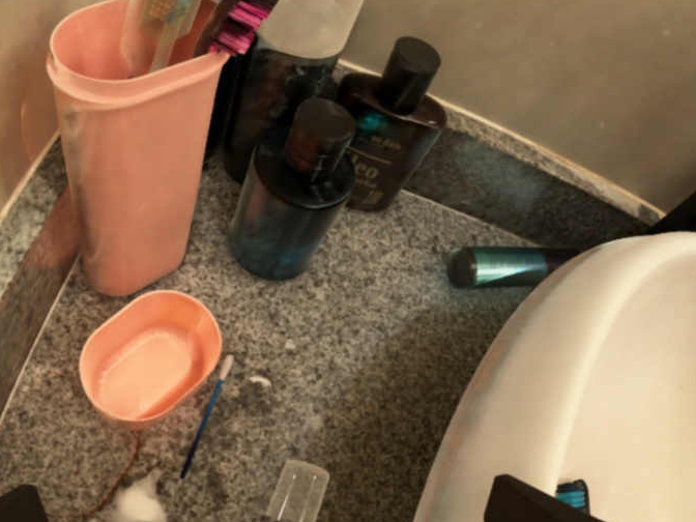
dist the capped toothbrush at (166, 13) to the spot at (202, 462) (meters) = 0.199
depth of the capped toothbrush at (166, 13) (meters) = 0.154
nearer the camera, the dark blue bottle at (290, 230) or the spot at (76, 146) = spot at (76, 146)
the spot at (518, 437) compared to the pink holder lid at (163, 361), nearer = spot at (518, 437)
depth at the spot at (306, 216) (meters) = 0.242
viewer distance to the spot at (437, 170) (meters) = 0.342
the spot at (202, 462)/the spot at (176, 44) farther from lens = spot at (202, 462)
